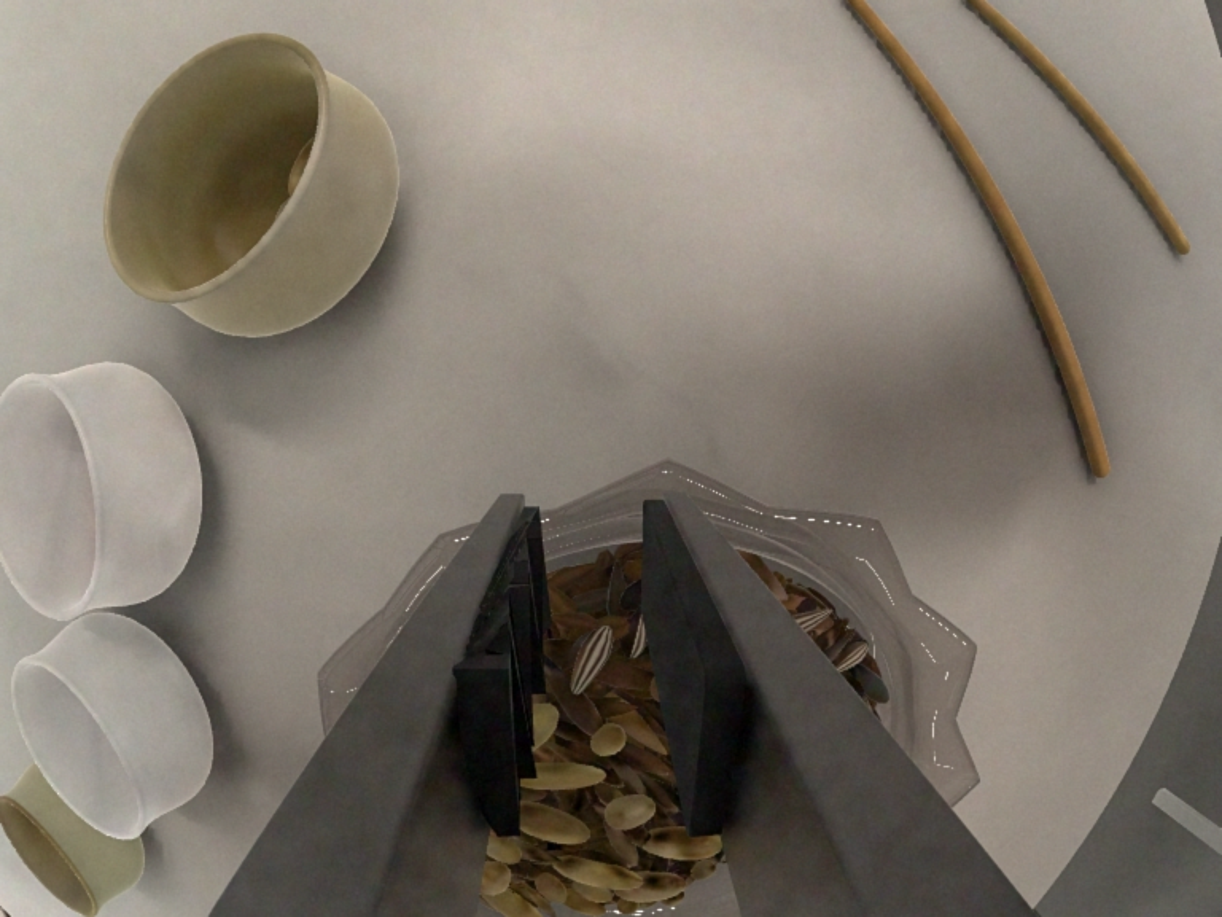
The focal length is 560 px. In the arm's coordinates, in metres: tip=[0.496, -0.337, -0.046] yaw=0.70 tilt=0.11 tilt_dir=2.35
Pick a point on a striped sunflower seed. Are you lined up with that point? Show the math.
Striped sunflower seed: pixel (589, 669)
Going straight down, the gripper lands at: (593, 520)
Offset right in the image: about -0.001 m
Offset up in the image: about -0.040 m
Image right, in the arm's axes = (cos(yaw), sin(yaw)) = (cos(0.70), sin(0.70)) = (0.765, 0.644)
Image up, in the arm's axes = (-sin(yaw), cos(yaw)) = (-0.644, 0.765)
Move = offset right * image right + offset up * image up = -0.001 * (0.765, 0.644) + (-0.040) * (-0.644, 0.765) = (0.025, -0.031) m
Target = tip + move = (0.496, -0.337) + (0.025, -0.031) = (0.521, -0.368) m
Length of the move = sqrt(0.025^2 + (-0.031)^2) = 0.040 m
Lined up (within 0.02 m)? 0.040 >= 0.02, so no
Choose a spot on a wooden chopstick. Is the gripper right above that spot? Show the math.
Wooden chopstick: pixel (1068, 362)
Going straight down, the gripper lands at: (593, 520)
Offset right in the image: about 0.167 m
Offset up in the image: about 0.043 m
Image right, in the arm's axes = (cos(yaw), sin(yaw)) = (cos(0.70), sin(0.70)) = (0.765, 0.644)
Image up, in the arm's axes = (-sin(yaw), cos(yaw)) = (-0.644, 0.765)
Move = offset right * image right + offset up * image up = 0.167 * (0.765, 0.644) + 0.043 * (-0.644, 0.765) = (0.100, 0.140) m
Target = tip + move = (0.496, -0.337) + (0.100, 0.140) = (0.596, -0.197) m
Length of the move = sqrt(0.100^2 + 0.140^2) = 0.172 m
Lined up (within 0.02 m)? 0.172 >= 0.02, so no
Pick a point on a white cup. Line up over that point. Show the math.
White cup: pixel (69, 464)
Going straight down, the gripper lands at: (593, 520)
Offset right in the image: about -0.188 m
Offset up in the image: about 0.011 m
Image right, in the arm's axes = (cos(yaw), sin(yaw)) = (cos(0.70), sin(0.70)) = (0.765, 0.644)
Image up, in the arm's axes = (-sin(yaw), cos(yaw)) = (-0.644, 0.765)
Move = offset right * image right + offset up * image up = -0.188 * (0.765, 0.644) + 0.011 * (-0.644, 0.765) = (-0.151, -0.113) m
Target = tip + move = (0.496, -0.337) + (-0.151, -0.113) = (0.345, -0.450) m
Length of the move = sqrt((-0.151)^2 + (-0.113)^2) = 0.189 m
Lined up before moving (within 0.02 m)? 0.189 >= 0.02, so no
